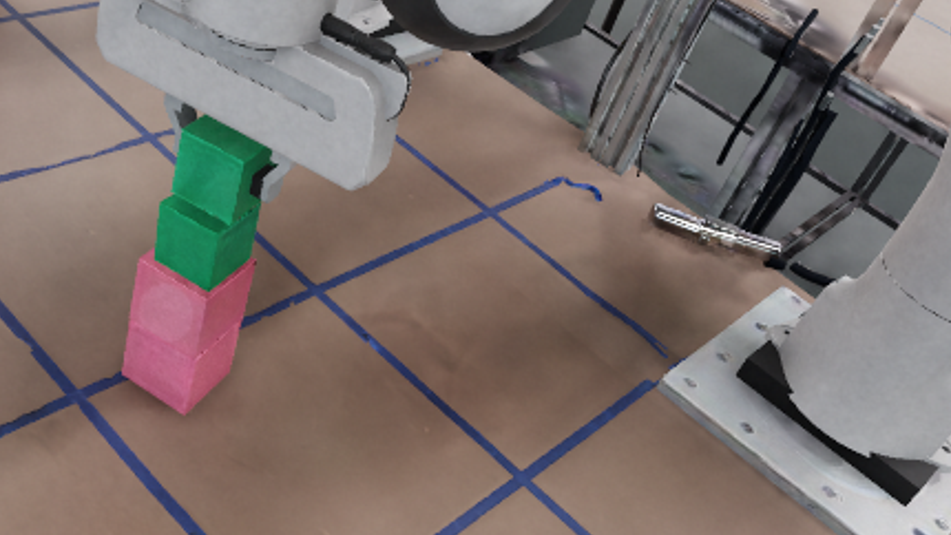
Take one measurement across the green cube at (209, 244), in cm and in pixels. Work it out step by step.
Actual size ≈ 6.6 cm
Endpoints: (157, 239), (252, 249)
Size in pixels = √((252 − 157)² + (249 − 239)²) = 96 px
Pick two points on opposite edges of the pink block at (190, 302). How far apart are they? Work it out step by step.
Actual size ≈ 8.0 cm
Endpoints: (132, 293), (242, 311)
Size in pixels = √((242 − 132)² + (311 − 293)²) = 111 px
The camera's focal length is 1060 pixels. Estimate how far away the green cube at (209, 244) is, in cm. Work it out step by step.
Depth = focal length × actual size / size in pixels = 1060 × 6.6 / 96 = 72.9 cm
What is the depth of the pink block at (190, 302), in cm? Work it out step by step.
Depth = focal length × actual size / size in pixels = 1060 × 8.0 / 111 = 76.4 cm
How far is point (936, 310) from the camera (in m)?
0.82
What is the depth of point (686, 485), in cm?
85.8
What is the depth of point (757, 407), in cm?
93.2
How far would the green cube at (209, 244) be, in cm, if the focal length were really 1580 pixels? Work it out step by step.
Depth = focal length × actual size / size in pixels = 1580 × 6.6 / 96 = 108.6 cm
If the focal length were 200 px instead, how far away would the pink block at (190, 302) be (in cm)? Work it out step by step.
Depth = focal length × actual size / size in pixels = 200 × 8.0 / 111 = 14.4 cm
